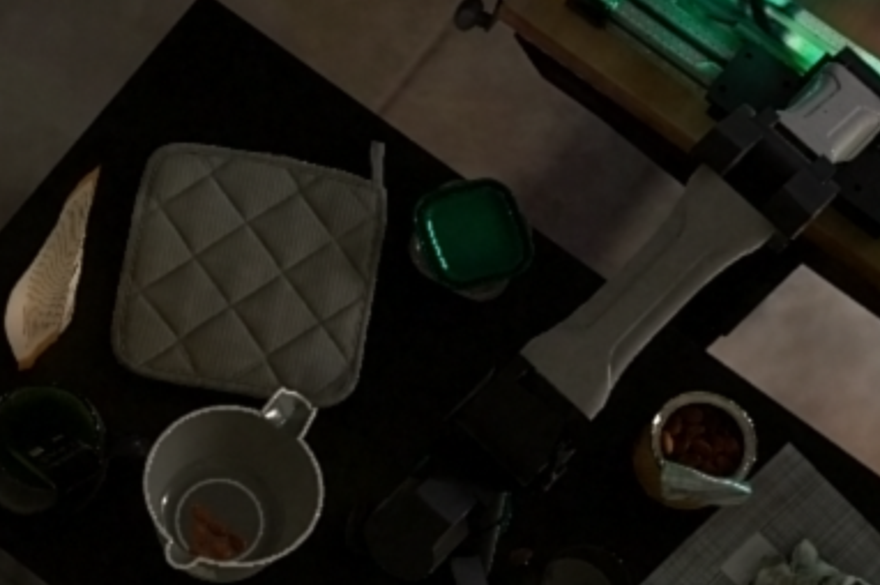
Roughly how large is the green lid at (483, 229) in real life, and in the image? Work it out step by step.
True size ≈ 9.1 cm
Opposite edges: (421, 250), (522, 217)
Size in pixels = √((522 − 421)² + (250 − 217)²) = 106 px
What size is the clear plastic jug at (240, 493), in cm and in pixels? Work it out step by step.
True size ≈ 13.1 cm
Opposite edges: (217, 405), (260, 568)
Size in pixels = √((260 − 217)² + (568 − 405)²) = 169 px
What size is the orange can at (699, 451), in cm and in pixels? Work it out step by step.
True size ≈ 9.9 cm
Opposite edges: (631, 451), (755, 451)
Size in pixels = 755 − 631 = 124 px
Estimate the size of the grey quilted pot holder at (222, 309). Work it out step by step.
True size ≈ 20.9 cm
Opposite edges: (129, 236), (375, 280)
Size in pixels = √((375 − 129)² + (280 − 236)²) = 250 px
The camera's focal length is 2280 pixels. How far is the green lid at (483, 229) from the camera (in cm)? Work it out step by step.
Depth = focal length × true size ÷ size in pixels = 2280 × 9.1 ÷ 106 = 195.7 cm
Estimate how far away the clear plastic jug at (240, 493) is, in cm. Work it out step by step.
Depth = focal length × true size ÷ size in pixels = 2280 × 13.1 ÷ 169 = 176.7 cm
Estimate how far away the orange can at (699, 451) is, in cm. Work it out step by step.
Depth = focal length × true size ÷ size in pixels = 2280 × 9.9 ÷ 124 = 182.0 cm
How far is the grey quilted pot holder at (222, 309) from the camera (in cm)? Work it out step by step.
Depth = focal length × true size ÷ size in pixels = 2280 × 20.9 ÷ 250 = 190.6 cm
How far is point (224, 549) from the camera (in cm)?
183.9
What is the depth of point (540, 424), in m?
1.55
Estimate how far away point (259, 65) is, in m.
1.99
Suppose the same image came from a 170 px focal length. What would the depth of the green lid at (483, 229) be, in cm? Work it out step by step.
Depth = focal length × true size ÷ size in pixels = 170 × 9.1 ÷ 106 = 14.6 cm
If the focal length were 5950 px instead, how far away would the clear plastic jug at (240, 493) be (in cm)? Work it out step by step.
Depth = focal length × true size ÷ size in pixels = 5950 × 13.1 ÷ 169 = 461.2 cm
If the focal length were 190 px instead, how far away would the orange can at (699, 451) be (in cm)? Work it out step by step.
Depth = focal length × true size ÷ size in pixels = 190 × 9.9 ÷ 124 = 15.2 cm
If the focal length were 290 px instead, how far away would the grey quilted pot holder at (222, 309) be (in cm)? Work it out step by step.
Depth = focal length × true size ÷ size in pixels = 290 × 20.9 ÷ 250 = 24.2 cm
